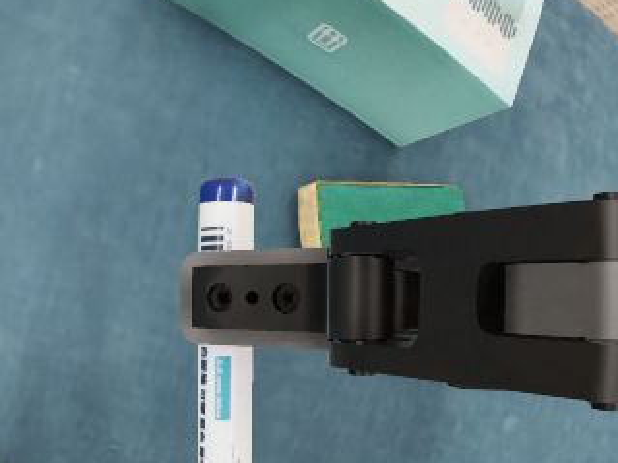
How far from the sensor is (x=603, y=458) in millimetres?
432

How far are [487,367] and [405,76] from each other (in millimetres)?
234

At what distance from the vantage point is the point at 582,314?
0.07 meters

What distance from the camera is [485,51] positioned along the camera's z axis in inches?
10.80

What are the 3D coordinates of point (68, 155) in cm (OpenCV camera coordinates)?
(-11.1, -3.8, 27.5)

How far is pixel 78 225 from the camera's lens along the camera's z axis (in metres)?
0.27

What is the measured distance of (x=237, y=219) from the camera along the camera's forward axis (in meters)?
0.15

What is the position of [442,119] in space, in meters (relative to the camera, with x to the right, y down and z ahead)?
(0.069, -0.059, 0.313)

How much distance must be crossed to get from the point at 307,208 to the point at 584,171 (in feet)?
0.81

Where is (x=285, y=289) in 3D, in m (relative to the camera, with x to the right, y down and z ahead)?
(-0.005, 0.012, 0.130)

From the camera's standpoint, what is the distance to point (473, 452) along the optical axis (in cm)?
36.8

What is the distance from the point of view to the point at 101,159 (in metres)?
0.28

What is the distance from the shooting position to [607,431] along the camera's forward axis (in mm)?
435

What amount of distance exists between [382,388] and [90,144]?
0.670ft

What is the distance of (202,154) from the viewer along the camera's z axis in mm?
305
